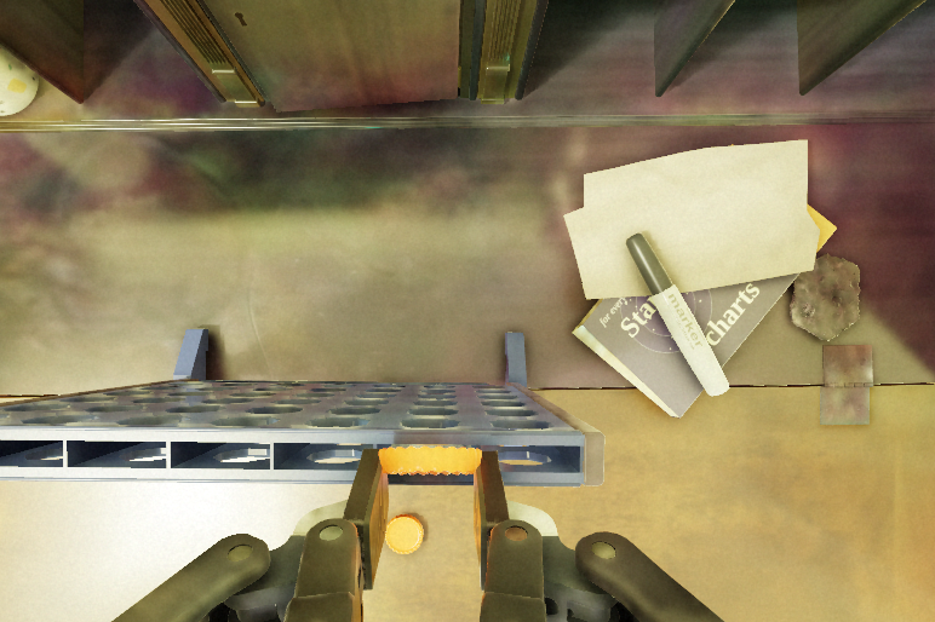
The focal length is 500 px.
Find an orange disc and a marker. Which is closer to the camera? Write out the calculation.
Orange disc: pixel (397, 459), depth ≈ 14.1 cm
Marker: pixel (695, 358), depth ≈ 37.2 cm
Compare the depths: 14.1 < 37.2
Closer to the camera: orange disc
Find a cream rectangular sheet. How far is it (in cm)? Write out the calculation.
Location: (747, 226)
Opposite edges: (571, 240), (806, 201)
Size in pixels = √((806 - 571)² + (240 - 201)²) = 238 px
True size ≈ 18.1 cm
Distance = focal length · true size / size in pixels = 500 · 18.1 / 238 = 38.0 cm
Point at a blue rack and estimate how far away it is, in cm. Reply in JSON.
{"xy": [432, 414], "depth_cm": 23.2}
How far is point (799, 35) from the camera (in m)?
0.41
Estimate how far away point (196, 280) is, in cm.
41.7
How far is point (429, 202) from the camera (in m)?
0.42
